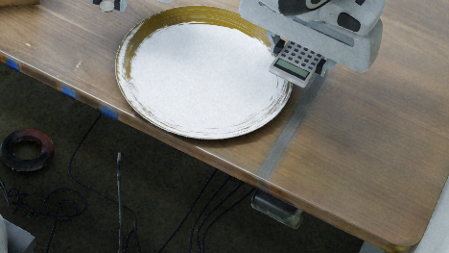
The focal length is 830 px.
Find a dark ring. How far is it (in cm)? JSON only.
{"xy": [42, 160], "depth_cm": 211.3}
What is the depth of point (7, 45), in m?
1.23
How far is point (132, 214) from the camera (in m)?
2.06
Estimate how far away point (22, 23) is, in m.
1.26
